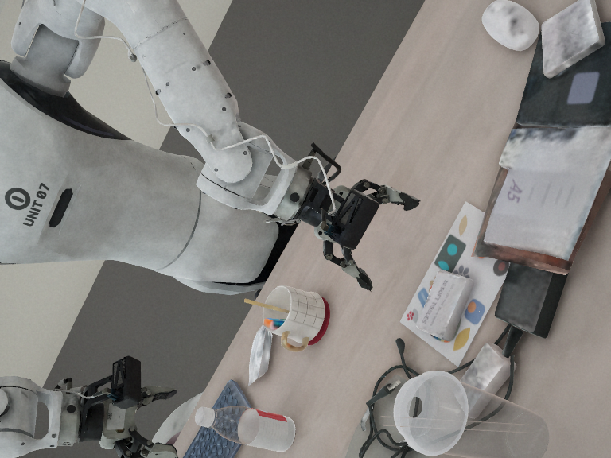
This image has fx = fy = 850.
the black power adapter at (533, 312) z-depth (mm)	1069
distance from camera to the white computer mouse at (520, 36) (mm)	1247
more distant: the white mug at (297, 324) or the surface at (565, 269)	white mug at (297, 324)
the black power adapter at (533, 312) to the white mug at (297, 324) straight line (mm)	443
